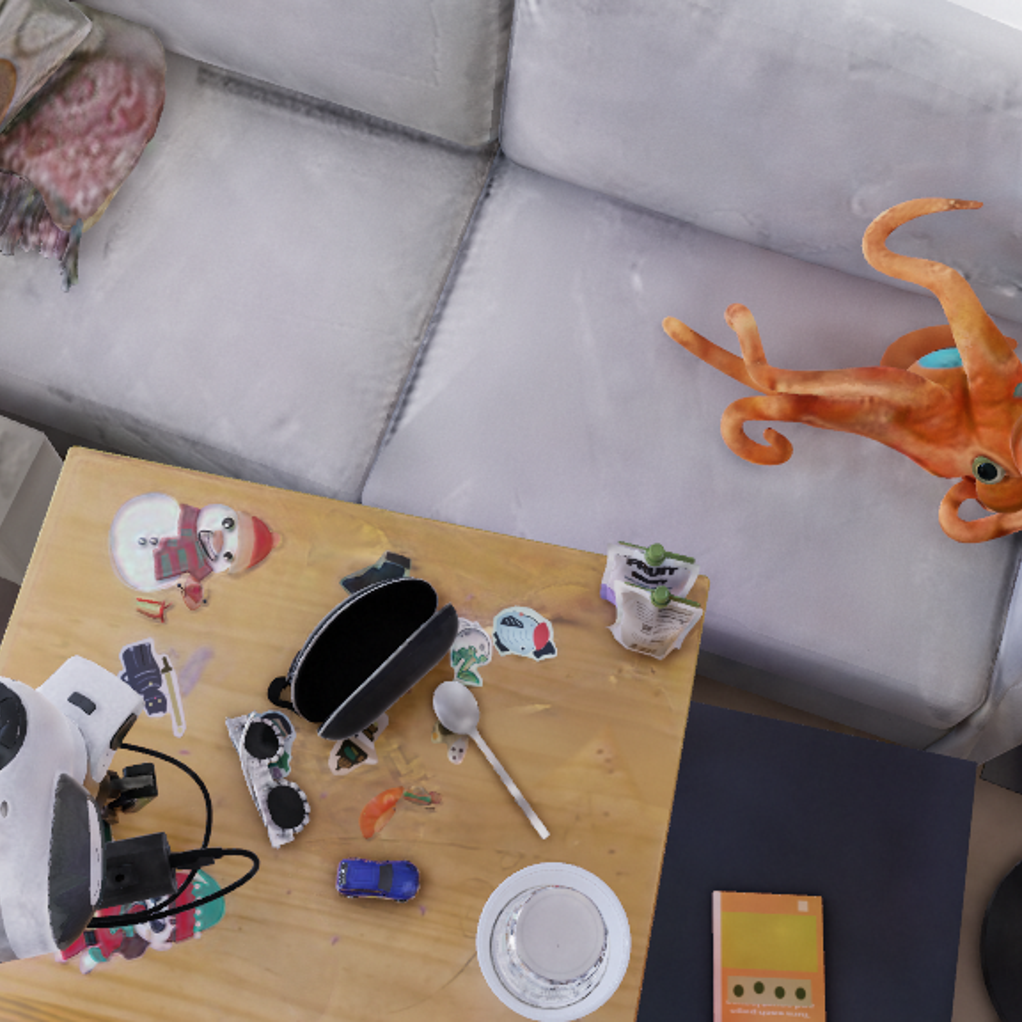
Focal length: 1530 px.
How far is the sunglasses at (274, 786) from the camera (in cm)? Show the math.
Actual size ≈ 10.5 cm
Edges: (248, 718), (293, 833)
Size in pixels = √((293 − 248)² + (833 − 718)²) = 123 px
Depth = focal length × actual size / size in pixels = 1530 × 10.5 / 123 = 130.6 cm
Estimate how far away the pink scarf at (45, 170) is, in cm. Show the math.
Actual size ≈ 38.2 cm
Edges: (3, 253), (124, 19)
Size in pixels = √((124 − 3)² + (253 − 19)²) = 263 px
Depth = focal length × actual size / size in pixels = 1530 × 38.2 / 263 = 222.2 cm
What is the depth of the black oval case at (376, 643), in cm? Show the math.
Actual size ≈ 16.2 cm
Edges: (302, 718), (433, 587)
Size in pixels = √((433 − 302)² + (718 − 587)²) = 185 px
Depth = focal length × actual size / size in pixels = 1530 × 16.2 / 185 = 134.0 cm
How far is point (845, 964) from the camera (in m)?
1.811
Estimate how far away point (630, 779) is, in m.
1.339
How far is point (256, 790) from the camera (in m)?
1.292
